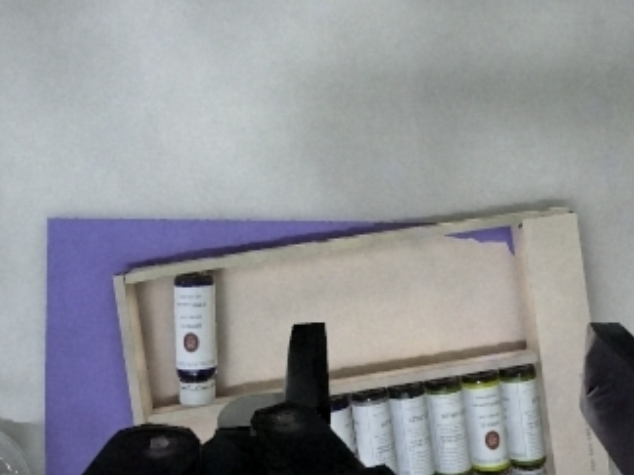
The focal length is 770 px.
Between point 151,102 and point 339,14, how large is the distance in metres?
0.131

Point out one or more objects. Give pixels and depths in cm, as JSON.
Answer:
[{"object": "white bottle", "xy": [202, 368], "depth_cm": 46.4}]

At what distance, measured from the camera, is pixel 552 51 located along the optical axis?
1.624ft

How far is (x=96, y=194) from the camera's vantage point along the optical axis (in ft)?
1.581

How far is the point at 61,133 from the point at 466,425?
31.1 cm

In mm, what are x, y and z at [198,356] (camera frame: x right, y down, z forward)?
(-70, 71, 462)

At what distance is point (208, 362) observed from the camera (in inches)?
18.34

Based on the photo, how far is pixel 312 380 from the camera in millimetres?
138

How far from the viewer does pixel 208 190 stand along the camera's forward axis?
486mm

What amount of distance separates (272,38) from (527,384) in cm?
27.0

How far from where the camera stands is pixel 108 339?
485 mm

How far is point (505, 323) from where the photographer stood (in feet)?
1.638

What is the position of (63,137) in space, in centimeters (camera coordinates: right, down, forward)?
(-15.7, -6.2, 47.9)

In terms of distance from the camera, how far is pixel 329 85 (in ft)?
1.598

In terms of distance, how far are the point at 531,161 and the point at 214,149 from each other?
20.6 cm
